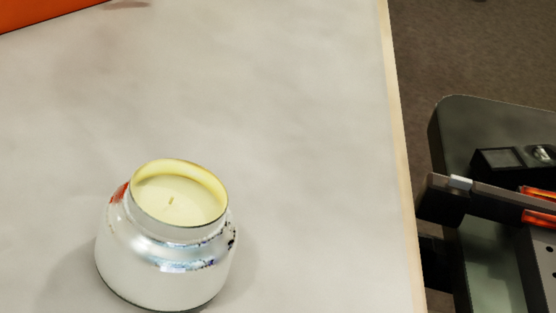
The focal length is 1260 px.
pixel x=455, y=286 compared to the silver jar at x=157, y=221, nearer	silver jar at x=157, y=221
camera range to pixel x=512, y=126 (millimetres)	1006
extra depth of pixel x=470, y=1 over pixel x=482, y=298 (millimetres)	1776
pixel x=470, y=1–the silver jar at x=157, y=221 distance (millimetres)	2007
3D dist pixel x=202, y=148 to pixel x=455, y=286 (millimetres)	200
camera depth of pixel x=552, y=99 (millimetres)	2412
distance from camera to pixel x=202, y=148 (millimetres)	854
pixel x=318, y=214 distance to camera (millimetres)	831
